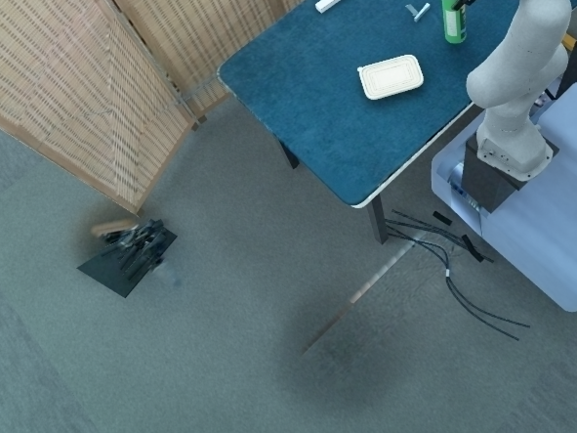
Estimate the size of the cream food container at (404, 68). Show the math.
Physical size: about 18.8 cm
Edges: (362, 85), (420, 69)
Apparent size = sqrt((420 - 362)^2 + (85 - 69)^2) = 60 px
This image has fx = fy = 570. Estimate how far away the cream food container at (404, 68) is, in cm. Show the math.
Depth = focal length * physical size / apparent size = 570 * 18.8 / 60 = 178.6 cm
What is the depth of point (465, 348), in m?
2.094
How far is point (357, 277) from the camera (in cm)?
225.5
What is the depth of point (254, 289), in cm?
227.6
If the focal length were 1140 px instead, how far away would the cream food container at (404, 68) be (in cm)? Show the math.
Depth = focal length * physical size / apparent size = 1140 * 18.8 / 60 = 357.2 cm
